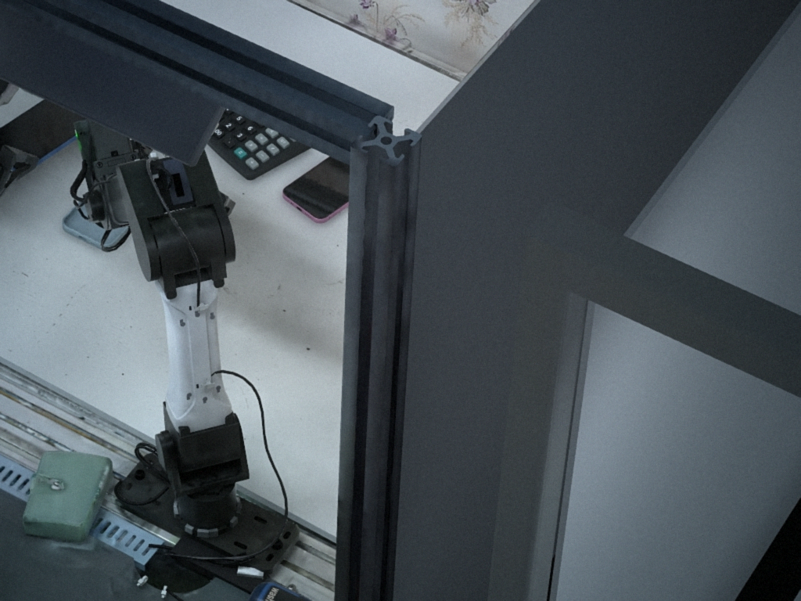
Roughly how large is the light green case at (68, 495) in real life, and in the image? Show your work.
Physical span ≈ 8.0 cm
Edge pixels: (29, 488), (102, 502)
Span in the image = √((102 − 29)² + (502 − 488)²) = 74 px
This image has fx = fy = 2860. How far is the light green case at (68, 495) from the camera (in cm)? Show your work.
Depth = focal length × physical span ÷ span in the image = 2860 × 8.0 ÷ 74 = 309.2 cm
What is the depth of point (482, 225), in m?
2.436
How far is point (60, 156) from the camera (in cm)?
349.3
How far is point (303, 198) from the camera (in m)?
3.451
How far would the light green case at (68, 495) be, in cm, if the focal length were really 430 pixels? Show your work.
Depth = focal length × physical span ÷ span in the image = 430 × 8.0 ÷ 74 = 46.5 cm
